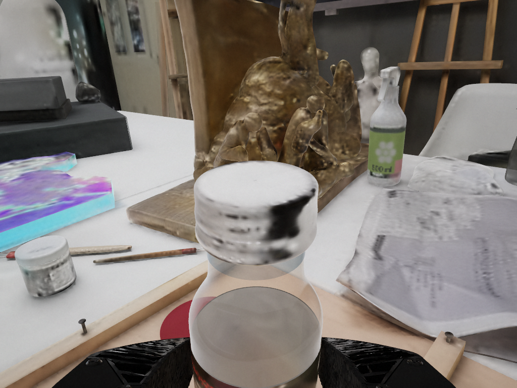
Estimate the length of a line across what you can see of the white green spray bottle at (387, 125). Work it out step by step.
Actual size ≈ 19.2 cm
Opposite edges: (384, 185), (390, 87)
Size in the image = √((390 − 384)² + (185 − 87)²) = 98 px
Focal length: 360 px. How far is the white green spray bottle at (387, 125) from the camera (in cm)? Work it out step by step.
Depth = focal length × actual size / size in the image = 360 × 19.2 / 98 = 70.5 cm
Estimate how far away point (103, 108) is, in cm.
129.6
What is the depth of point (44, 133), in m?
1.009
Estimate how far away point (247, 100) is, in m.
0.672
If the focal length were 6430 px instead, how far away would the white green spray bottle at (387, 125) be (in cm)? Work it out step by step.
Depth = focal length × actual size / size in the image = 6430 × 19.2 / 98 = 1259.8 cm
